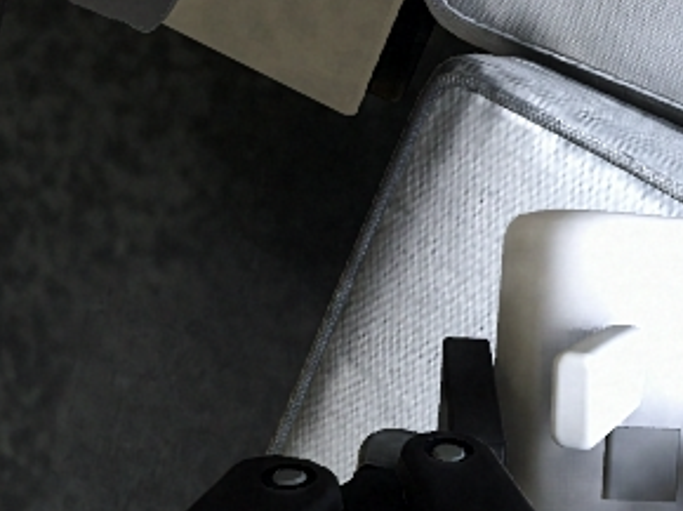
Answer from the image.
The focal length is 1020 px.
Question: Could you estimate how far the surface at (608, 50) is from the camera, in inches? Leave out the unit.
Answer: 14.9

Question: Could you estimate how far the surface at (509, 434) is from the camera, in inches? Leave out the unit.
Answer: 5.8

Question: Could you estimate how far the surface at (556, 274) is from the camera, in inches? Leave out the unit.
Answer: 5.6

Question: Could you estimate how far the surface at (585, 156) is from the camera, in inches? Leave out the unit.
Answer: 11.7

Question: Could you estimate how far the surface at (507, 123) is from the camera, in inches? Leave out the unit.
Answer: 12.0

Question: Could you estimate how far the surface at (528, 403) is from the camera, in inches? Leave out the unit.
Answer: 5.7

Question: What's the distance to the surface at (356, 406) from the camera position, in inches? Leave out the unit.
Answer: 13.2

